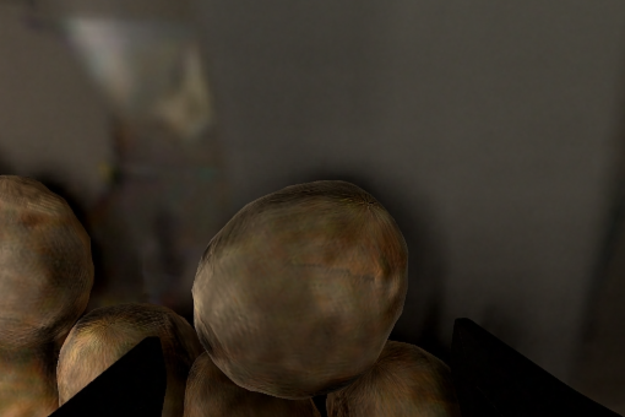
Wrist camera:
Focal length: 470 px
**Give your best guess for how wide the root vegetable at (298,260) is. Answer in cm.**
Close to 4.9 cm.

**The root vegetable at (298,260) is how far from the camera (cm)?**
Close to 9.0 cm.

